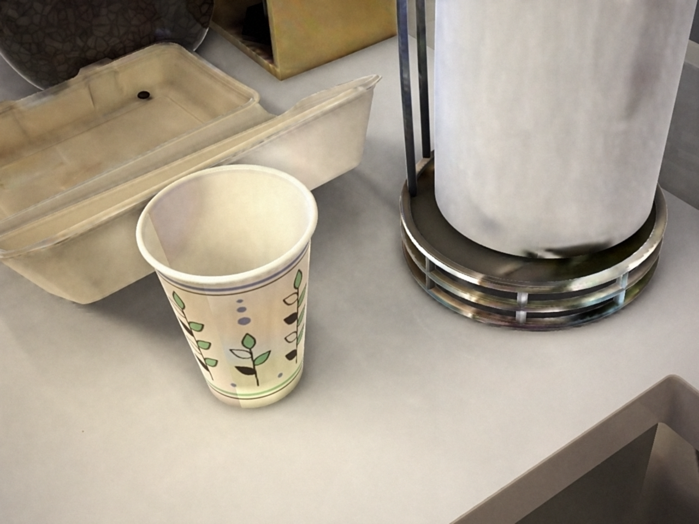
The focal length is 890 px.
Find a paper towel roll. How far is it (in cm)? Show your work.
Location: (522, 184)
Opposite edges: (406, 164), (660, 164)
Apparent span = 660 - 406 = 254 px
Actual span ≈ 15.0 cm
Distance from the camera = focal length * actual span / apparent span = 890 * 15.0 / 254 = 52.6 cm
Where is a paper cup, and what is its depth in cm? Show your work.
Location: (245, 269)
Opposite edges: (200, 170), (301, 372)
Apparent span = sqrt((301 - 200)^2 + (372 - 170)^2) = 226 px
Actual span ≈ 12.5 cm
Distance from the camera = focal length * actual span / apparent span = 890 * 12.5 / 226 = 49.2 cm
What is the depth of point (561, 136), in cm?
45.6
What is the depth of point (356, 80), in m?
0.570
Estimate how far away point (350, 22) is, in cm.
76.3
